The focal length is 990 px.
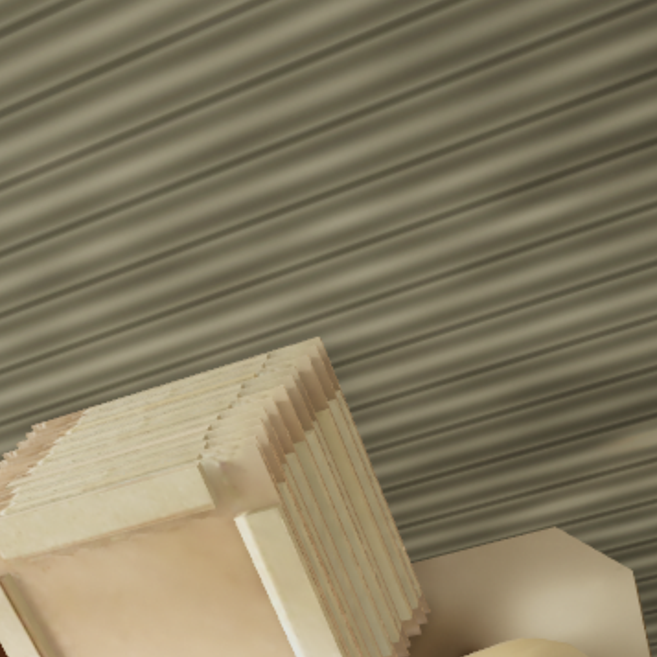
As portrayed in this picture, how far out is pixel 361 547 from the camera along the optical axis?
4.262ft

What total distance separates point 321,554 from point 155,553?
208mm

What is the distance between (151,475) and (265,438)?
0.144 meters

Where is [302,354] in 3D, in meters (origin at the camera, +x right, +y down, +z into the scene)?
(-0.033, 0.034, 1.280)

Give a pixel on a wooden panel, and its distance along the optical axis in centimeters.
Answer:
(321, 530), 124.7 centimeters

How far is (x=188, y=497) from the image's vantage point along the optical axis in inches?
45.75

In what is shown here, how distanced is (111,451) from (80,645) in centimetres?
26.8

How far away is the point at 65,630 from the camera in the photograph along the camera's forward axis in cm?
127.8

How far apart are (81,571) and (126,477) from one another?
156 millimetres

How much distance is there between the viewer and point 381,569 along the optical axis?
1.337 metres

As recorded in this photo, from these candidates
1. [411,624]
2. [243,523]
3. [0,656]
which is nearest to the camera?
[243,523]

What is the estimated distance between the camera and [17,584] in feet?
4.157

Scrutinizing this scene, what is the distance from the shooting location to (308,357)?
126.1 centimetres

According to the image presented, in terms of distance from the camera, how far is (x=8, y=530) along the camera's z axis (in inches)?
48.20

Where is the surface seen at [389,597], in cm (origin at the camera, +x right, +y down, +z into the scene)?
(8.4, 37.1, 134.3)

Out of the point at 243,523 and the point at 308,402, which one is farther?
the point at 308,402

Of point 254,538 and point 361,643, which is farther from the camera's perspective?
point 361,643

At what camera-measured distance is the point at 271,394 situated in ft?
4.035
